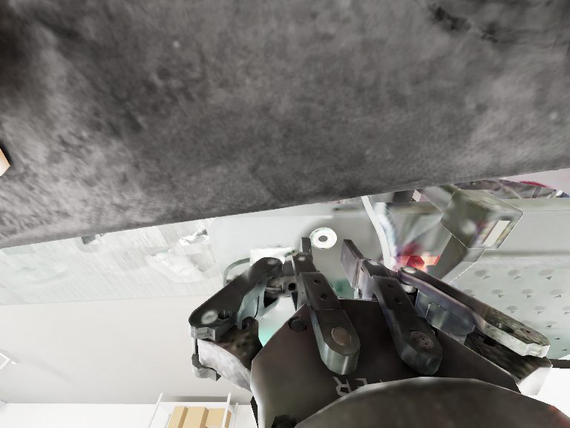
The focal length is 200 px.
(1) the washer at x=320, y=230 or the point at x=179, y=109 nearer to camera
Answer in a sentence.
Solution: Comparing the washer at x=320, y=230 and the point at x=179, y=109, the smaller distance from the camera belongs to the point at x=179, y=109.
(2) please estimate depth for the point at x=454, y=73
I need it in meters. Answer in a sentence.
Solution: From the viewpoint of this photo, the point at x=454, y=73 is 0.073 m away.
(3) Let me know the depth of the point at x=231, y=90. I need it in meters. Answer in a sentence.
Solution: The point at x=231, y=90 has a depth from the camera of 0.078 m.
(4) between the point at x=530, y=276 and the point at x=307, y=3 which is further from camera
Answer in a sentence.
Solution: Given the point at x=530, y=276 and the point at x=307, y=3, the farther one from the lens is the point at x=530, y=276.
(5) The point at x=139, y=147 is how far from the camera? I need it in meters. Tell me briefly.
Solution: The point at x=139, y=147 is at a depth of 0.091 m.
